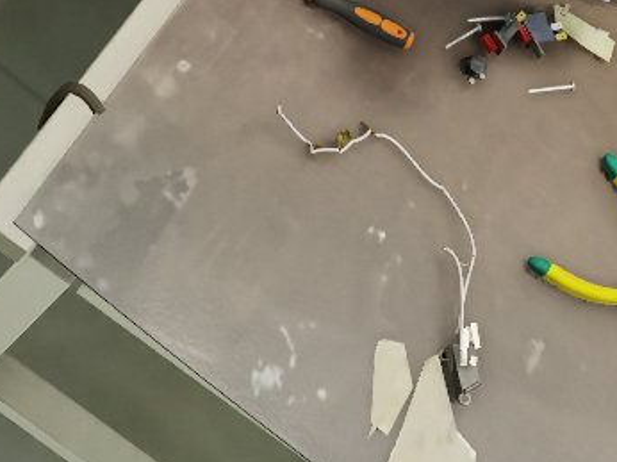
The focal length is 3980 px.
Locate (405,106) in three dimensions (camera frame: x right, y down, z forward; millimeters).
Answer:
(78, -100, 3194)

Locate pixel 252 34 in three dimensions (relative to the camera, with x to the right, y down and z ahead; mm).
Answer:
(-45, -156, 3169)

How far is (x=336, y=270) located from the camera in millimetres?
3144

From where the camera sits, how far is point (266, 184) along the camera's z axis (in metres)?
3.14

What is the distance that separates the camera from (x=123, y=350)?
12.104ft

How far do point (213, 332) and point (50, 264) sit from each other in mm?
140

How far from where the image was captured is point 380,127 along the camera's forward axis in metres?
3.18

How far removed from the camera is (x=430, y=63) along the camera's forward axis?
3.21 meters

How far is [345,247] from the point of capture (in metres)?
3.15

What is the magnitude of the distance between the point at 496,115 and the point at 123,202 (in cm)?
32.4

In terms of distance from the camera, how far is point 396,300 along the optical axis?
3.15 metres

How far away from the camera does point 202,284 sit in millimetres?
3109
